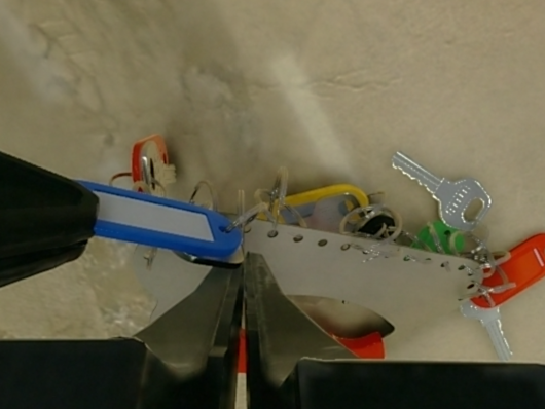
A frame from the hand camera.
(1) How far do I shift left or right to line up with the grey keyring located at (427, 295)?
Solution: 0.075 metres to the right
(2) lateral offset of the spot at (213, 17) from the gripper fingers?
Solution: 0.014 metres to the left
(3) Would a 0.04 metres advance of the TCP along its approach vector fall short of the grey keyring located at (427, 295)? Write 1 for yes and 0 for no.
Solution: 0
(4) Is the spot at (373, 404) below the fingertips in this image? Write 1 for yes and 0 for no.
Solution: 1
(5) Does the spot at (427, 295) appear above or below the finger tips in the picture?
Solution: below
